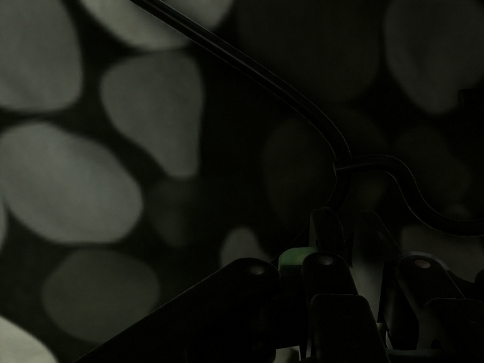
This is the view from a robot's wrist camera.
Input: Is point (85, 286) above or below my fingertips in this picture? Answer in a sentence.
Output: In the picture, point (85, 286) is below the fingertips.
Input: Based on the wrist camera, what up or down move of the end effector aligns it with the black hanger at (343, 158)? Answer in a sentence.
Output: Measured in the wrist cam image, the black hanger at (343, 158)'s vertical distance from the end effector's aim line is 0.026 m up.
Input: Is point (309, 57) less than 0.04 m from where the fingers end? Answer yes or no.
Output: no
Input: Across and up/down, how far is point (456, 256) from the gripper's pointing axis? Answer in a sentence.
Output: In the gripper frame, pointing the fingers straight at point (456, 256) calls for a shift of 0.048 m right and 0.015 m down.
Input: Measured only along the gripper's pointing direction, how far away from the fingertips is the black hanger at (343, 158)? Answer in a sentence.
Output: Measured along the approach axis, the fingertips are short of the black hanger at (343, 158) by 0.008 m.
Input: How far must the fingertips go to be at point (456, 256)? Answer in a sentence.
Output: Point (456, 256) is located 0.051 m from the end effector's fingertips.
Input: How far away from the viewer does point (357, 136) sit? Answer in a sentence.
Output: The scene depth at point (357, 136) is 0.173 m.
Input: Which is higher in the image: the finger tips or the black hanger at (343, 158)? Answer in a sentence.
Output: In the image, the black hanger at (343, 158) appears higher than the finger tips.
